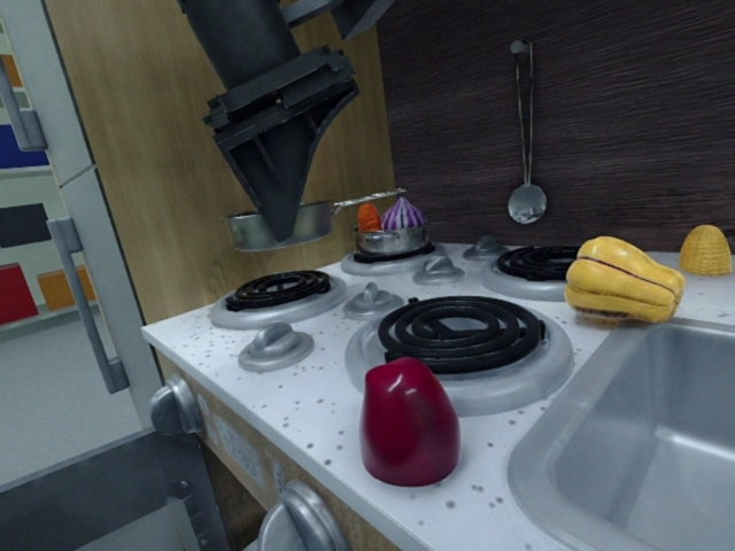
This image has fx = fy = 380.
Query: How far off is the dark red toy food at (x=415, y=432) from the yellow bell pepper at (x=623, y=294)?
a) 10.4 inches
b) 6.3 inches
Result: b)
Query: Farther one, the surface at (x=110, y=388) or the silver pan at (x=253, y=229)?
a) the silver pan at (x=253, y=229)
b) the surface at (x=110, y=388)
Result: b)
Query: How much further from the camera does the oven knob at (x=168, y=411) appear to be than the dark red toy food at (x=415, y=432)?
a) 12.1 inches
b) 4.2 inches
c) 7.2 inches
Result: c)
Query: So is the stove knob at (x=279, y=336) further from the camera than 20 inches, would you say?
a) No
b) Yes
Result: a)
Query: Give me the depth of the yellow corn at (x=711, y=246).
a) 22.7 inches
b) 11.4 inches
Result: b)
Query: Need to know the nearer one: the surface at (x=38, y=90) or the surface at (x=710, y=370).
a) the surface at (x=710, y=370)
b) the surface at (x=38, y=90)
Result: a)
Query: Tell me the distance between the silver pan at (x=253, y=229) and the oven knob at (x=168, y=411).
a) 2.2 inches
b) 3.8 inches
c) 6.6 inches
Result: c)
